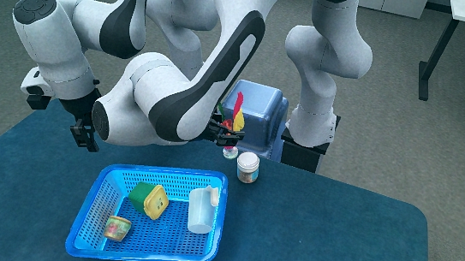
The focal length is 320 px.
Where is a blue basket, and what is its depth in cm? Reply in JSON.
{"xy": [217, 178], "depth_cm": 90.2}
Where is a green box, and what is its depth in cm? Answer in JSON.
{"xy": [144, 189], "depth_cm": 86.7}
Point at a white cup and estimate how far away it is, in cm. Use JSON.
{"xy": [201, 202], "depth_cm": 86.6}
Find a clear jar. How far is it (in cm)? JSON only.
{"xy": [247, 179], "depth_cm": 99.9}
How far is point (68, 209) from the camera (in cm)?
90.7
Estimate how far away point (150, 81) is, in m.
0.517
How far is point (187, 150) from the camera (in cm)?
109.0
